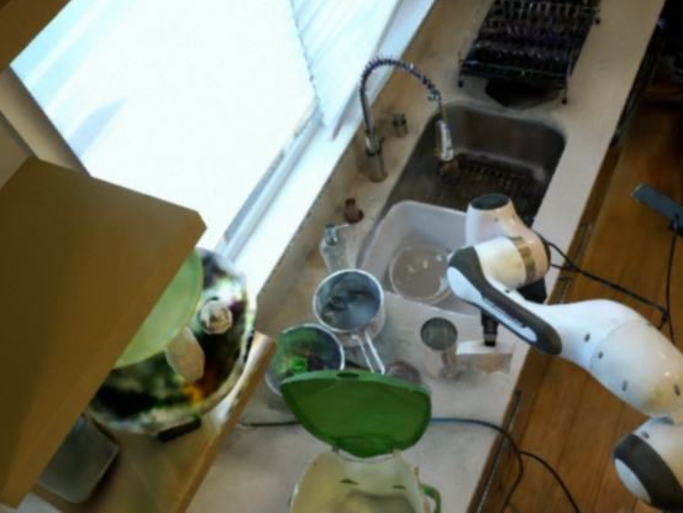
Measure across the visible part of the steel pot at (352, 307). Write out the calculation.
Physical size ≈ 16.1 cm
Edge pixels: (319, 322), (383, 322)
Apparent size = 383 - 319 = 64 px
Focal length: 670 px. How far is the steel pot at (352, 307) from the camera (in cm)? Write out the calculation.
Distance from the camera = focal length · physical size / apparent size = 670 · 16.1 / 64 = 168.5 cm
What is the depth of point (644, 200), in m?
1.31
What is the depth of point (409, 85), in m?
2.13
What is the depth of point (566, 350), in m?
1.00
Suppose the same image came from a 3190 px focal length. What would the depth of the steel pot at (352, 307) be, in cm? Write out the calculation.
Distance from the camera = focal length · physical size / apparent size = 3190 · 16.1 / 64 = 802.5 cm
